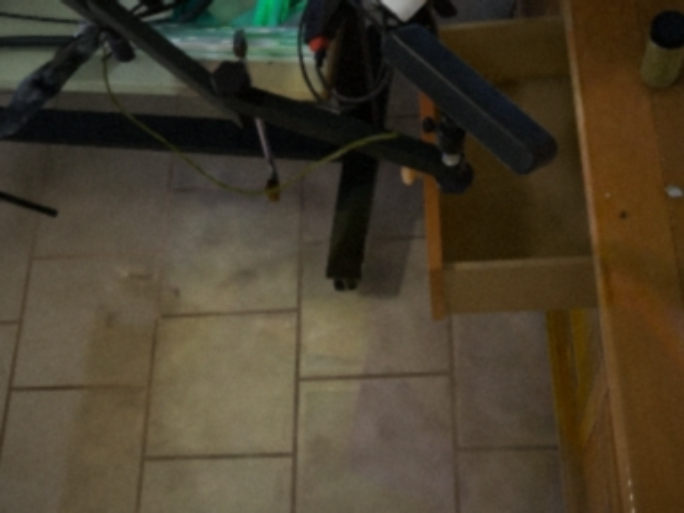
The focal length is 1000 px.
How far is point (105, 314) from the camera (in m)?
2.183
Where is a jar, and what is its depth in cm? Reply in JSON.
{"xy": [659, 73], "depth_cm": 116.9}
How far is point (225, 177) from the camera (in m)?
2.287
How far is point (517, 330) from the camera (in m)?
2.003
